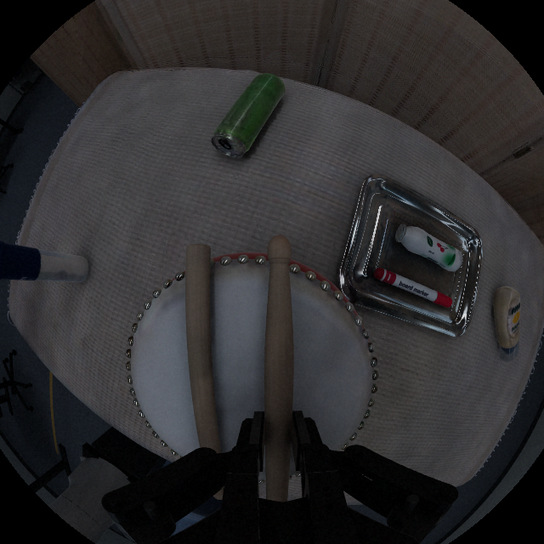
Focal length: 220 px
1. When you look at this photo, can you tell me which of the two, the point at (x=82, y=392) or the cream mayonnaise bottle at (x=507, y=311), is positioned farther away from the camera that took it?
point at (x=82, y=392)
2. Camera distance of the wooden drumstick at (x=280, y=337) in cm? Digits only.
11.3
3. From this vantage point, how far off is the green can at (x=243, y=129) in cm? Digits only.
24.4
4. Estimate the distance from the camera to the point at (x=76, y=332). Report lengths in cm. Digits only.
28.0
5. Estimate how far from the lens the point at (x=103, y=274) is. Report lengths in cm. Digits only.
28.6
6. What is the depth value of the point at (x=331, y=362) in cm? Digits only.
14.8
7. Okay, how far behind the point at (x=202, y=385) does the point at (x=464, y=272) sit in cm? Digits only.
14.6
